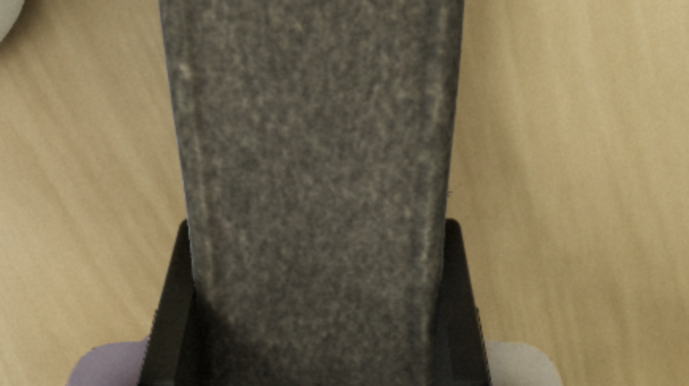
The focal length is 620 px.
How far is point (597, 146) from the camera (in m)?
0.195
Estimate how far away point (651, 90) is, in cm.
18.8
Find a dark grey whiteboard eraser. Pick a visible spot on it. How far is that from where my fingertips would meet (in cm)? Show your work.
Where the fingertips would meet: at (321, 236), depth ~ 13.8 cm
Dark grey whiteboard eraser: at (287, 192), depth ~ 10.9 cm
Ahead = object depth - fingertip depth = 10.9 - 13.8 = -2.9 cm
Right of the fingertips ~ -0.5 cm
Down from the fingertips ~ -1.4 cm
Straight-line distance = sqrt(ahead**2 + right**2 + down**2) = sqrt((-2.9)**2 + (-0.5)**2 + (-1.4)**2) = 3.3 cm
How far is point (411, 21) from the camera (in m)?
0.099
